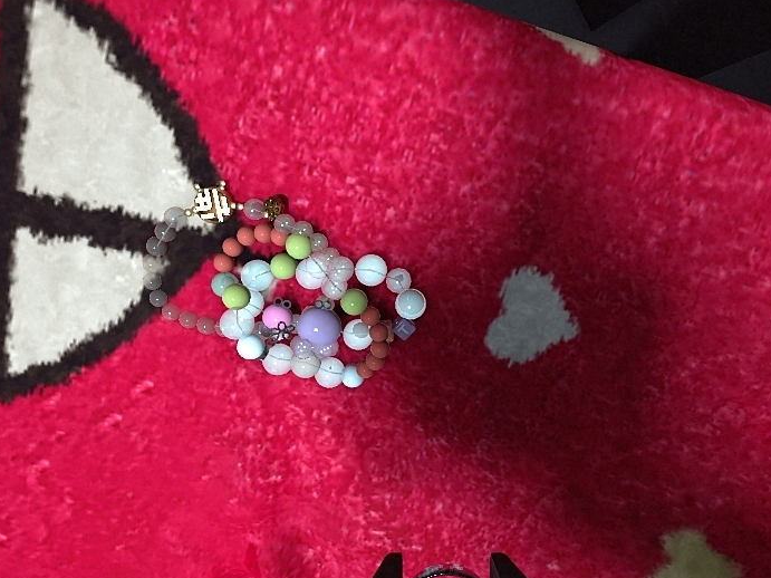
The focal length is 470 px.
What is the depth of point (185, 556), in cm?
16.4
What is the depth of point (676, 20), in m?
0.536
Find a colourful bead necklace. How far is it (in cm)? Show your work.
Position in the image: (259, 273)
Endpoints: (212, 282), (407, 339)
Apparent size = sqrt((407 - 212)^2 + (339 - 282)^2) = 203 px
Real size ≈ 6.2 cm
Depth = focal length * real size / apparent size = 470 * 6.2 / 203 = 14.4 cm
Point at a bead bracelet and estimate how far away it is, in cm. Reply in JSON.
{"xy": [212, 199], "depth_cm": 14.3}
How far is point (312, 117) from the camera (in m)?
0.141
